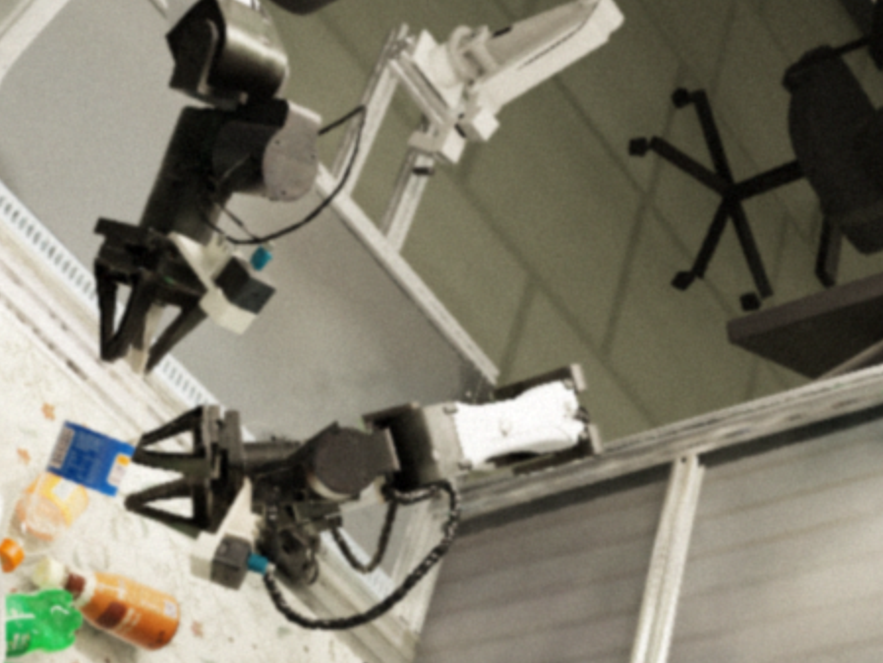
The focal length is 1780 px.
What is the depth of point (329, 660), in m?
2.065
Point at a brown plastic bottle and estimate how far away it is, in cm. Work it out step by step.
Location: (150, 618)
Edges: (105, 631), (127, 576)
Apparent size = √((127 − 105)² + (631 − 576)²) = 59 px
Real size ≈ 5.8 cm
Distance from the camera = focal length × real size / apparent size = 1780 × 5.8 / 59 = 175.0 cm
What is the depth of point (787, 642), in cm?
180.7
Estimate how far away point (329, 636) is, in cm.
207.6
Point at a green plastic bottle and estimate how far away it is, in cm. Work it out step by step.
Location: (54, 628)
Edges: (38, 590), (46, 653)
Apparent size = √((46 − 38)² + (653 − 590)²) = 64 px
Real size ≈ 6.0 cm
Distance from the camera = focal length × real size / apparent size = 1780 × 6.0 / 64 = 166.9 cm
